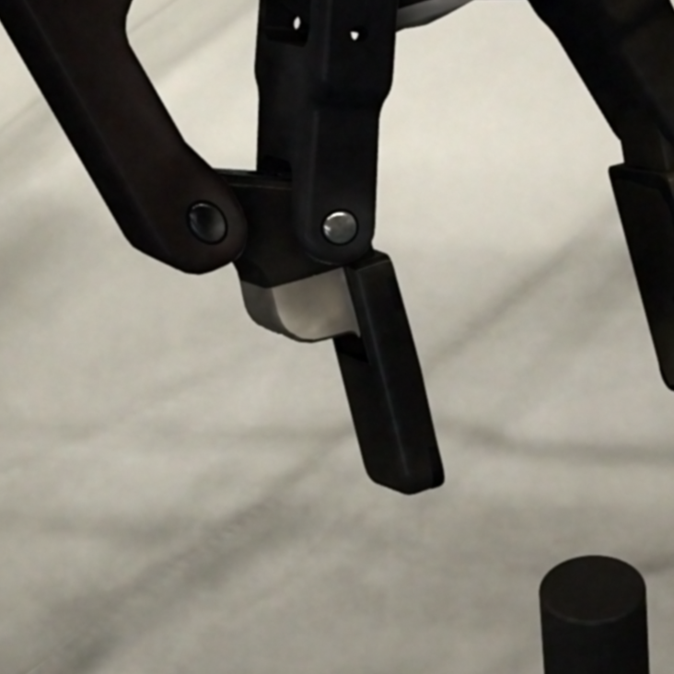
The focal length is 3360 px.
From the lens, the spot at pixel (x=585, y=284) is about 72.4 cm away.
Between the spot at pixel (x=369, y=17) and the spot at pixel (x=296, y=501), the distance is 19.3 cm.
In this image, the depth of the spot at pixel (x=369, y=17) is roughly 49.6 cm.
